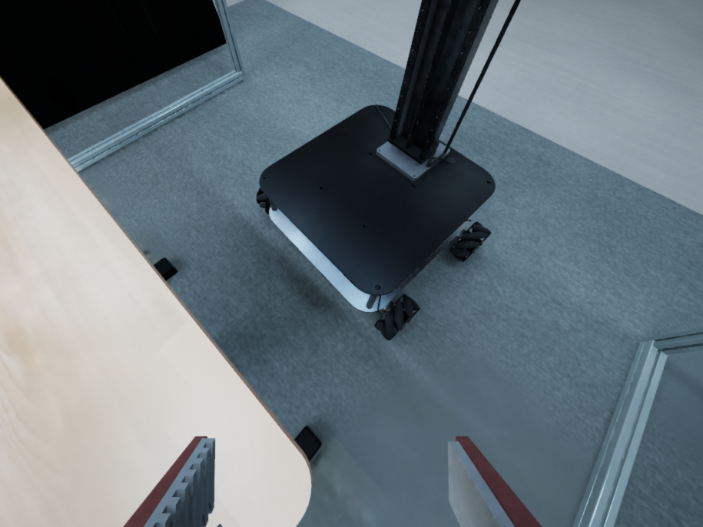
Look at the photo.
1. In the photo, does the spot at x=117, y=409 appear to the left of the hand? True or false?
true
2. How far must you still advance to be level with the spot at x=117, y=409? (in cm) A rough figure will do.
approximately 14 cm
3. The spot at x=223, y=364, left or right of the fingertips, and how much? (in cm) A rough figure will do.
left: 9 cm
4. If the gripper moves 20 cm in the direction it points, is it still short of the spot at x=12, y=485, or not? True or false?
false
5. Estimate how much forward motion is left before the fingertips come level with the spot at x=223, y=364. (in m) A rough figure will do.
approximately 0.16 m
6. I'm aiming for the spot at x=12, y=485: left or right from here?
left
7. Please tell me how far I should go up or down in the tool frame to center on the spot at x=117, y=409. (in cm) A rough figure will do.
down: 6 cm
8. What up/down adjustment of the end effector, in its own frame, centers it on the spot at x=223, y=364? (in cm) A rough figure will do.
down: 3 cm
